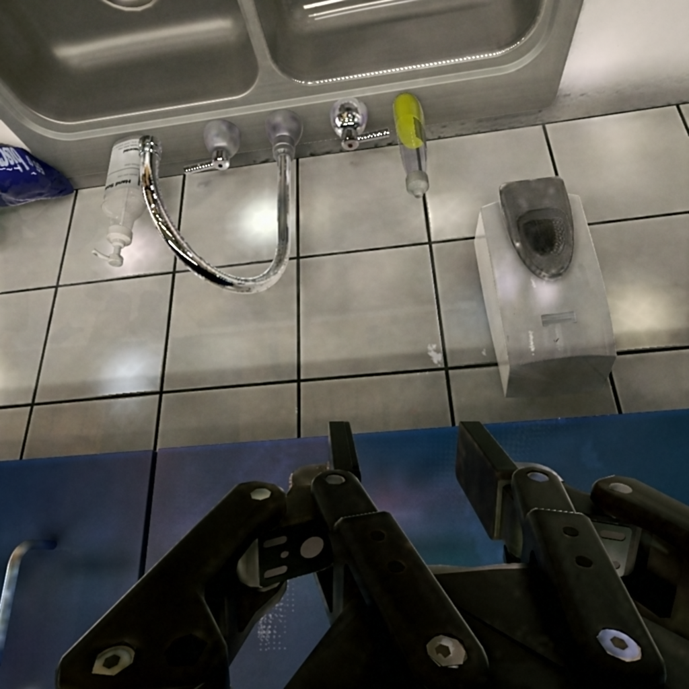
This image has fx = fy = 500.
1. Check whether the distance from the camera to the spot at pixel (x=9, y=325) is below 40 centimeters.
nope
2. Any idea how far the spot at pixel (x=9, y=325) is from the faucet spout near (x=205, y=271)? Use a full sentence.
The spot at pixel (x=9, y=325) and the faucet spout near (x=205, y=271) are 46 centimeters apart.
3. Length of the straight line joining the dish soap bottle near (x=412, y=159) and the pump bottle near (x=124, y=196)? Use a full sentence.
The distance of the dish soap bottle near (x=412, y=159) from the pump bottle near (x=124, y=196) is about 42 centimeters.
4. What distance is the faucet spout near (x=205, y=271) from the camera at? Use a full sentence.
The distance from the camera to the faucet spout near (x=205, y=271) comes out to 56 centimeters.
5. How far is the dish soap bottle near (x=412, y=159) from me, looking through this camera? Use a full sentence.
From the lens, the dish soap bottle near (x=412, y=159) is about 70 centimeters away.
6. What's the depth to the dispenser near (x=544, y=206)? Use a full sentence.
The depth of the dispenser near (x=544, y=206) is 62 centimeters.
